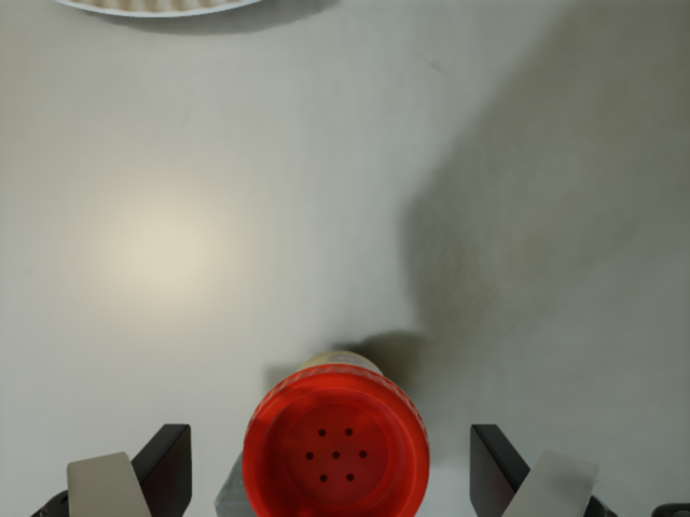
**Question:** Give the lateral move that would center the gripper on point x=671, y=142. [cm]
**Answer:** right 12.2 cm

**Question:** Give the lateral move that would center the gripper on point x=179, y=122. [cm]
**Answer:** left 5.8 cm

**Question:** Give the lateral move that would center the gripper on point x=429, y=409. [cm]
**Answer:** right 3.5 cm

**Question:** Project the fingertip-to-point x=429, y=409 vector onto the approach axis: how long is it (cm)?
**Answer:** approximately 4.3 cm

**Question:** In the direction the fingers point, how far is point x=179, y=122 ahead of the jaws (cm)?
**Answer:** approximately 4.7 cm

**Question:** For point x=179, y=122, give the up-or-down offset from the gripper's boresight in the wrist image. [cm]
**Answer:** up 10.2 cm

